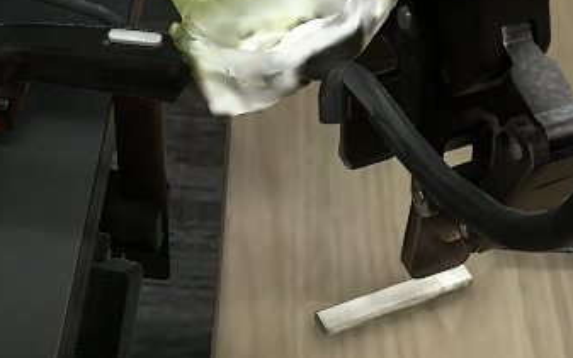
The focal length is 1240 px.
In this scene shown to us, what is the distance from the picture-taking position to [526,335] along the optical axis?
1.458ft

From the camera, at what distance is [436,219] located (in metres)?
0.371

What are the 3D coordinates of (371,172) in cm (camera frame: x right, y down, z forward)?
(3.4, -0.3, 49.4)

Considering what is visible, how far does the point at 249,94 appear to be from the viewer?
8.62 inches

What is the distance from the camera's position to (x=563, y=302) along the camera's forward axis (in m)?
0.455

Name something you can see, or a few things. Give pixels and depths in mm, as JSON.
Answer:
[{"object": "small bar", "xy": [417, 294], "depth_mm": 447}]

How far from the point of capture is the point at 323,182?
0.489 metres

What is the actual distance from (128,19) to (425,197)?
167 mm

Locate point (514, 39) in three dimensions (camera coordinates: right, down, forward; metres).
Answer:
(0.058, -0.035, 0.312)

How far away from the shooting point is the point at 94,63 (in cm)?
39.5

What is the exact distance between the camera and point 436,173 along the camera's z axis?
18.6 cm

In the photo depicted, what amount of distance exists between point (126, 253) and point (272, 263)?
0.191ft

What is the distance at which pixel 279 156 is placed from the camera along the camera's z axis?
497 millimetres
